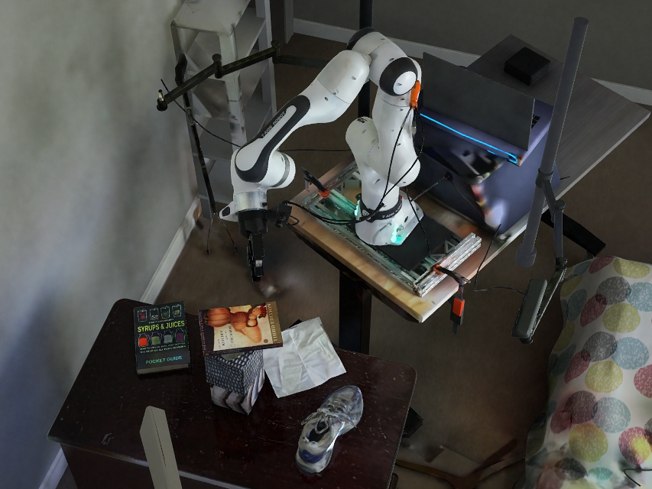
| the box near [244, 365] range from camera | 2.58 m. |
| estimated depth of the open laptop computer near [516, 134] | 3.03 m. |
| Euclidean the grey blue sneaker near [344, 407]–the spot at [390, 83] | 0.87 m. |
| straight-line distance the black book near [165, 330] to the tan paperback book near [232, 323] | 0.37 m. |
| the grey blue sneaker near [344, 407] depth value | 2.73 m. |
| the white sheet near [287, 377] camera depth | 2.86 m. |
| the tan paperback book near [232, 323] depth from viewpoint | 2.63 m. |
